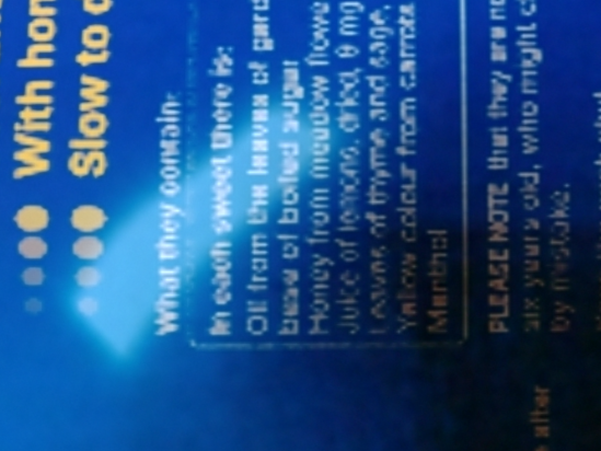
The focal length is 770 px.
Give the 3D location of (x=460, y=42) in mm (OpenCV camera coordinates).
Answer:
(14, -16, 66)

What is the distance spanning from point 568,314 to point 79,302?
0.042 meters

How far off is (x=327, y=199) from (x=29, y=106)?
0.027 m

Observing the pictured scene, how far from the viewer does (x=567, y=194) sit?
6.5 cm

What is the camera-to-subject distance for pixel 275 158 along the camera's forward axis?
67 mm

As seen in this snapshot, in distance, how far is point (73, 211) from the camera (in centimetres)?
6.7

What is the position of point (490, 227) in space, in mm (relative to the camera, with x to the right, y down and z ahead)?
(16, 0, 66)

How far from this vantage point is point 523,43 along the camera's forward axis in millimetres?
66

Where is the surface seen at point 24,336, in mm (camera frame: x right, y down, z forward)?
(-24, 10, 68)

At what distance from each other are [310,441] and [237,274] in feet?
0.051

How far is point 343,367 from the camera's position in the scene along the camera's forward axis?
66 mm

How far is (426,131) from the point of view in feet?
0.217

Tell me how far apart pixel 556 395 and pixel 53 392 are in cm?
4.3

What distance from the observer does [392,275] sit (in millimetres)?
66

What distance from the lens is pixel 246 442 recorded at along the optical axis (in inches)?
2.62

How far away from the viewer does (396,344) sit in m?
0.066
